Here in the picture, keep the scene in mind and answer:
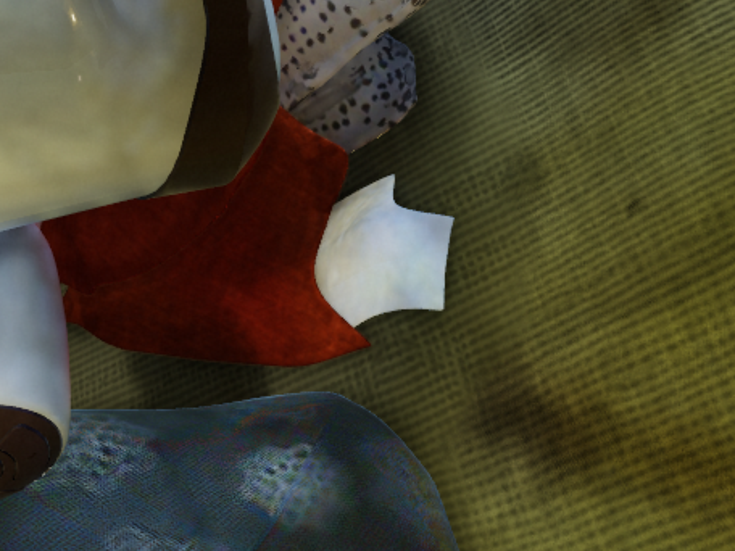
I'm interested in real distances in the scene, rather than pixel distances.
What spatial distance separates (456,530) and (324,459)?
0.08 metres

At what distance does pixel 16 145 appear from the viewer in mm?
248

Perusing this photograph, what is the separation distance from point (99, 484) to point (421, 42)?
0.34 m

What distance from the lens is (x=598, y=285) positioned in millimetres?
499

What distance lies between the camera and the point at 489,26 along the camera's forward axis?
0.59 metres

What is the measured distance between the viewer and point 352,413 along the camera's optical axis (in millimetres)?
519

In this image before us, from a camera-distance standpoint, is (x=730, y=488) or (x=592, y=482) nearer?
(x=730, y=488)

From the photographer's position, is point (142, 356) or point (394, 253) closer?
point (394, 253)

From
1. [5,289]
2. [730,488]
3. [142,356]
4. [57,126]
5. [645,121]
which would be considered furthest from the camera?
[142,356]

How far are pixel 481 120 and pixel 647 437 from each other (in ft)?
0.69

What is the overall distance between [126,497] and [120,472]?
0.051ft

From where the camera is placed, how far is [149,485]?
17.12 inches

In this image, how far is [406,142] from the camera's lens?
59.5 cm

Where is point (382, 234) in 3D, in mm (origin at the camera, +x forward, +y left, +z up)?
(555, -9, 24)

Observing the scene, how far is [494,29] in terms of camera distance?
0.59 metres

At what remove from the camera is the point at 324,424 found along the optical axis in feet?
1.65

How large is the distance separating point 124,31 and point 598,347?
32.3cm

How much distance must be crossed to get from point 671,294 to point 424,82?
0.21 meters

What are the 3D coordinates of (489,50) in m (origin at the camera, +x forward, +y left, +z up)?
(0.583, -0.074, 0.138)

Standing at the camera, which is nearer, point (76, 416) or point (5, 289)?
point (5, 289)

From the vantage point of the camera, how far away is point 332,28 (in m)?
0.51

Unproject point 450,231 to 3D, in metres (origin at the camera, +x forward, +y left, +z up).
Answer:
(0.555, -0.048, 0.026)

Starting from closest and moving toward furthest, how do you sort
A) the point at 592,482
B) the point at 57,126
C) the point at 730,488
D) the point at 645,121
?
the point at 57,126, the point at 730,488, the point at 592,482, the point at 645,121
